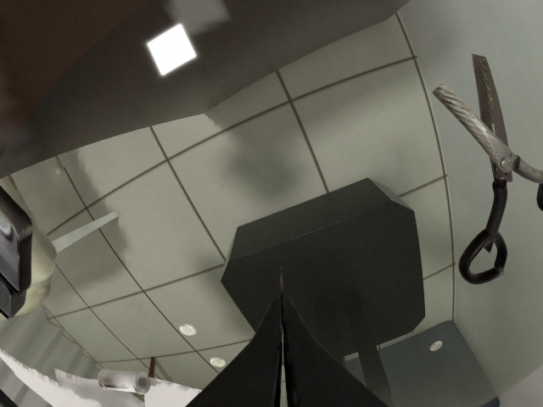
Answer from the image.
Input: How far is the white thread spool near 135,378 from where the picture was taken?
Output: Approximately 6.8 in.
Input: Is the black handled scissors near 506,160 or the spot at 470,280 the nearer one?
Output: The black handled scissors near 506,160.
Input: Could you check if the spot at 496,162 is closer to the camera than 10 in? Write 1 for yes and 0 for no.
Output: 1
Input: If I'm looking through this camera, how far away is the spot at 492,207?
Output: Approximately 4.8 in.
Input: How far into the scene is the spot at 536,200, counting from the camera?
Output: Approximately 4.8 in.
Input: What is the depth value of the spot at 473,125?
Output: Approximately 4.1 in.
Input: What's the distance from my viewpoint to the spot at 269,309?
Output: Approximately 3.6 in.
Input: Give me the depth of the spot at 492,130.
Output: Approximately 4.1 in.
